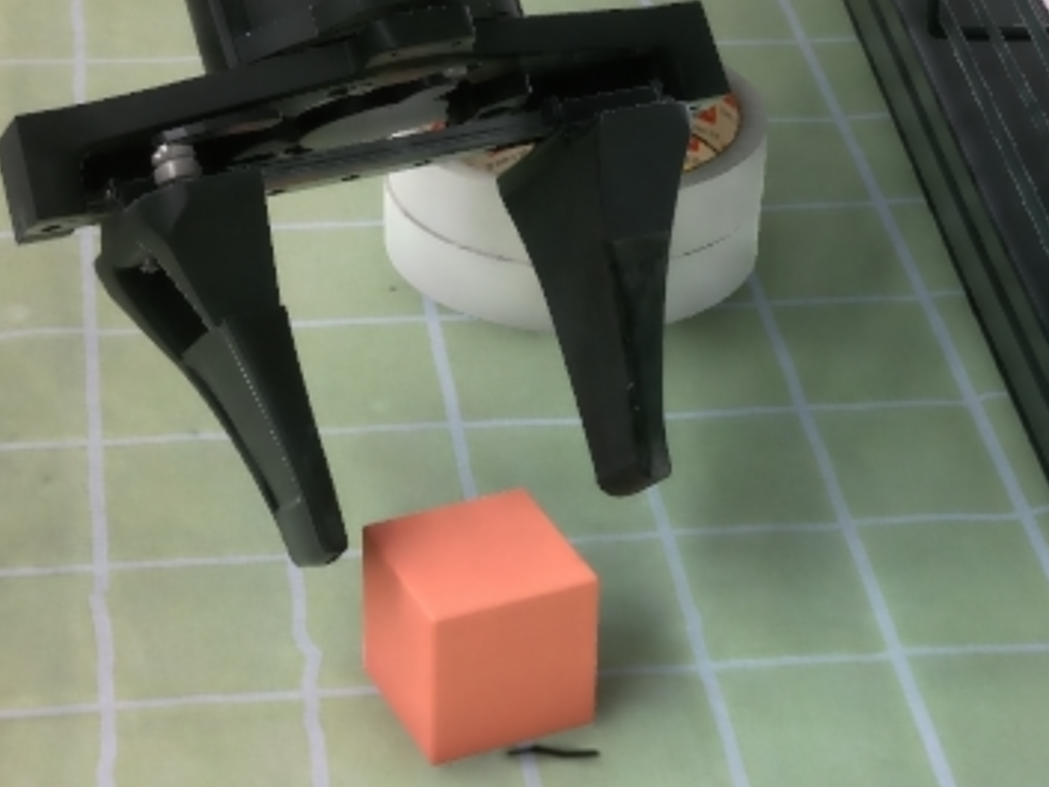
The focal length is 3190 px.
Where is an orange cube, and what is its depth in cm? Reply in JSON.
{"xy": [441, 595], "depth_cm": 59.6}
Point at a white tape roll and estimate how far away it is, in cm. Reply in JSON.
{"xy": [482, 292], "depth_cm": 74.4}
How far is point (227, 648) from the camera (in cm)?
63.7
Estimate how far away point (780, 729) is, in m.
0.625
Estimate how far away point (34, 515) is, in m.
0.672
